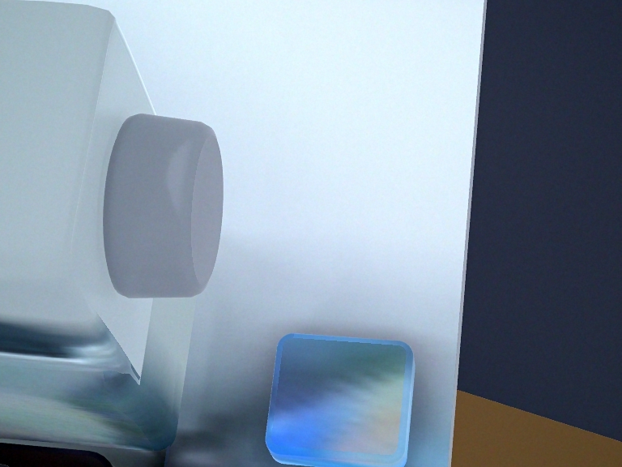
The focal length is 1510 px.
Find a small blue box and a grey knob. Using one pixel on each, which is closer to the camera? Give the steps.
Small blue box: pixel (316, 418), depth: about 73.0 cm
Grey knob: pixel (150, 220), depth: about 59.0 cm
Comparison: 59.0 < 73.0
Closer to the camera: grey knob
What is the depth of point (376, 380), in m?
0.735
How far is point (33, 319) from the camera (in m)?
0.596
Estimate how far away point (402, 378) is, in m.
0.734
